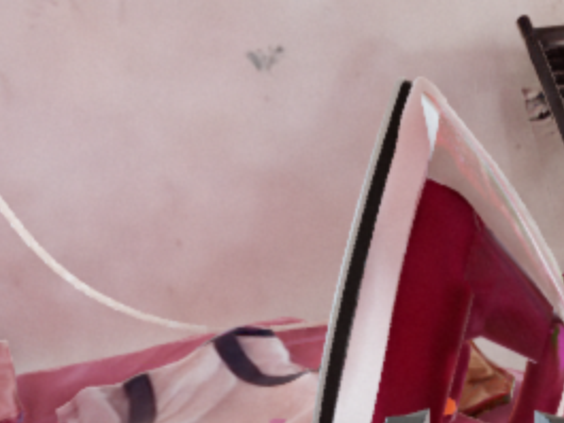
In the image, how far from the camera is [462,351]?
0.267m

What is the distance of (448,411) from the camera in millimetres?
250

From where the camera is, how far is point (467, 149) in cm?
23.8

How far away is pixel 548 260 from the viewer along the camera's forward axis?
23.5cm

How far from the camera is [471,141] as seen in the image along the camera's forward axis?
0.785 feet

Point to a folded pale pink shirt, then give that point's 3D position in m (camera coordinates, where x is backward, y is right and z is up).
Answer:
[198,421], at (-0.447, -0.052, -0.156)

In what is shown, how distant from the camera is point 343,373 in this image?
0.245 metres

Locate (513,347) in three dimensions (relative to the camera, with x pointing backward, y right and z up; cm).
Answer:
(-24.6, 10.7, -6.2)

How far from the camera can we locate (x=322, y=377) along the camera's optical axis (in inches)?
9.71

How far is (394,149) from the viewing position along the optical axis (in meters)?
0.244

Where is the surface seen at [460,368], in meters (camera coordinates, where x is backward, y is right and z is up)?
(-0.261, 0.087, -0.075)
